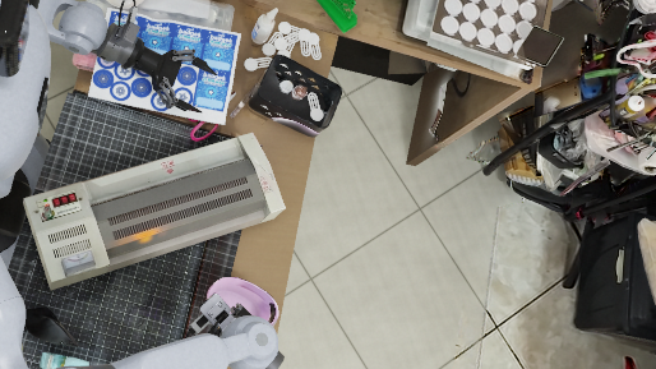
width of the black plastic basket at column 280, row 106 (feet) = 0.6
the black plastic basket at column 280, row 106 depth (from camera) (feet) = 6.9
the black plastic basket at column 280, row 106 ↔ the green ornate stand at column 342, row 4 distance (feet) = 0.9
